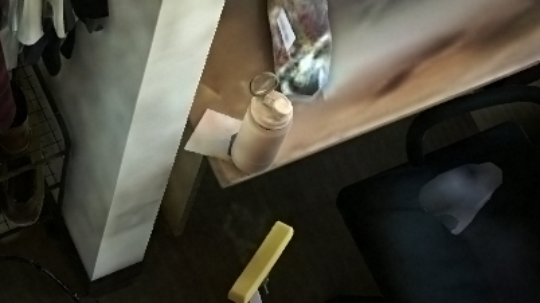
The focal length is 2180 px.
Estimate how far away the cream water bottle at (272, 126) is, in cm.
421.8
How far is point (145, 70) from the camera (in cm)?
384.9
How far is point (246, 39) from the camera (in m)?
4.55
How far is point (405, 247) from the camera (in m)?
4.67
